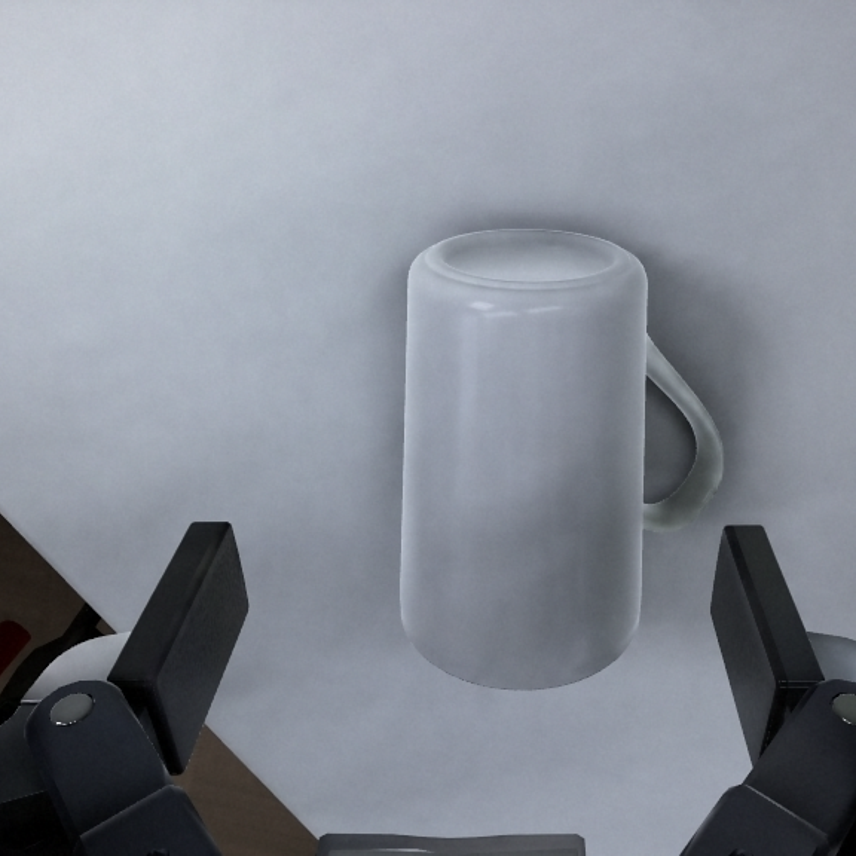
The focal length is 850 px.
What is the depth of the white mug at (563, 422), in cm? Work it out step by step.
Actual size ≈ 14.2 cm
Edge pixels: (557, 686), (569, 231)
Apparent size = √((569 − 557)² + (686 − 231)²) = 455 px
Depth = focal length × actual size / apparent size = 850 × 14.2 / 455 = 26.5 cm
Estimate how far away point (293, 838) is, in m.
1.66
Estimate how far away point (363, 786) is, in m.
0.43
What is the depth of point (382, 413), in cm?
31.4
